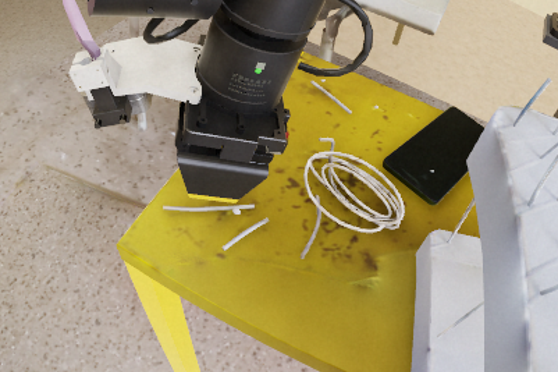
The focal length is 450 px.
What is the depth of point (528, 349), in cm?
16.5
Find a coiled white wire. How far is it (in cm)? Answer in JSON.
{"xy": [372, 181], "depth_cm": 39.8}
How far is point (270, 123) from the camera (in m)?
0.269
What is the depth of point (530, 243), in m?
0.203
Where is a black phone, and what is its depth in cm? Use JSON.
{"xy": [426, 172], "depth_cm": 43.8}
